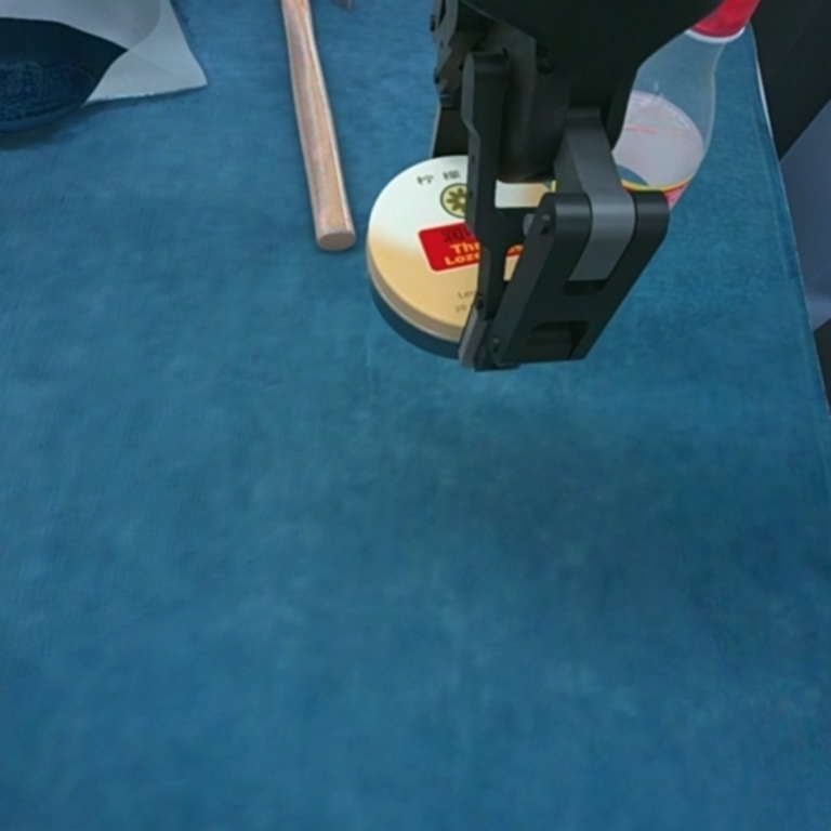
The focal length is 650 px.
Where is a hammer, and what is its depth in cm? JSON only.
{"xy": [307, 73], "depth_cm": 50.5}
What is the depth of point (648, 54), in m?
0.13
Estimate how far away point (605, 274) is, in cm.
14.3
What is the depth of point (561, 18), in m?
0.12
